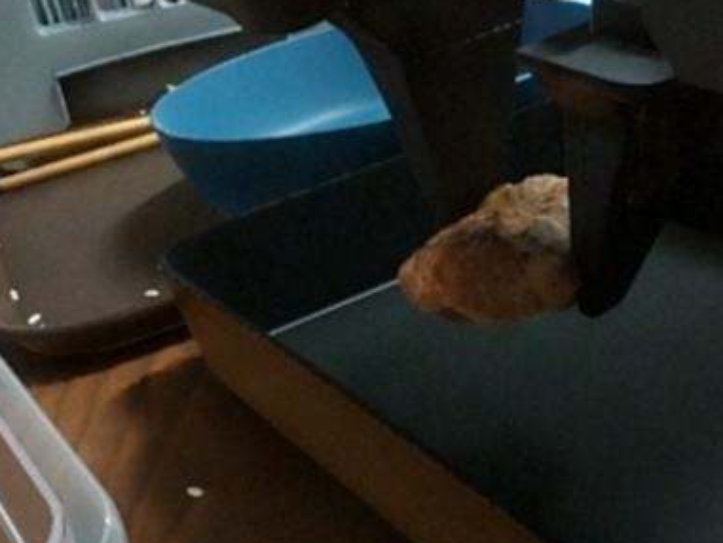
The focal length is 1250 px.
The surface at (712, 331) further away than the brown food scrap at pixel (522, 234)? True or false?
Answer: true
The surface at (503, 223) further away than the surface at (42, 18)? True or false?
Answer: false
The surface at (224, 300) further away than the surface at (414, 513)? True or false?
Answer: true
